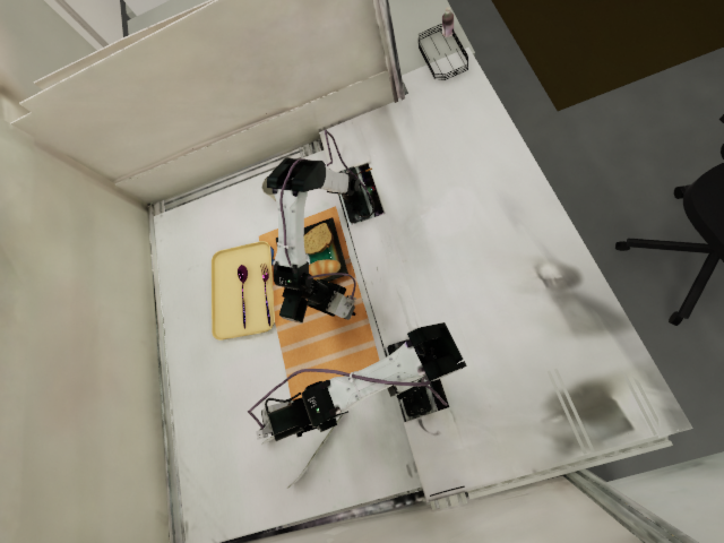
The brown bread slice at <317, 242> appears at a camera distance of 1206 mm.
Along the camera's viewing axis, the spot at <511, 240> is 1103 mm out.
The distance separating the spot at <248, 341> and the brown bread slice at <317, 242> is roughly 383 mm.
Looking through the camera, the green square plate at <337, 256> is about 1195 mm away.
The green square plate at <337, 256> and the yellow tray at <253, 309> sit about 324 mm from each other.
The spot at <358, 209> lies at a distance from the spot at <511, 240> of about 481 mm.
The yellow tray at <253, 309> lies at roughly 1225 mm from the camera.
